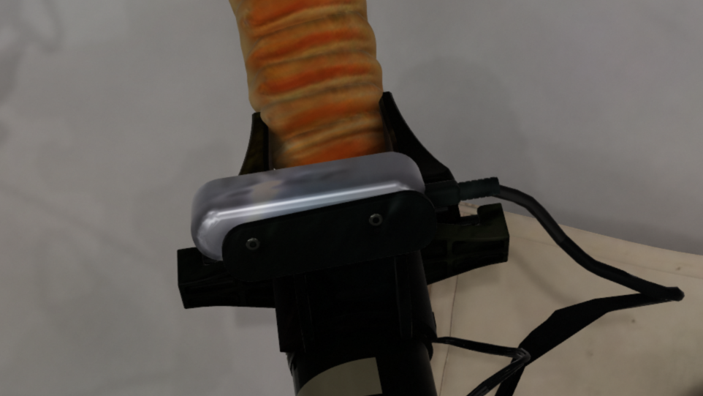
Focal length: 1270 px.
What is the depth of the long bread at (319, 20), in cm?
61.5
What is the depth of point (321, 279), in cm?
49.0
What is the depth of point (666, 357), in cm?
70.9
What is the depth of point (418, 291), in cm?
52.5
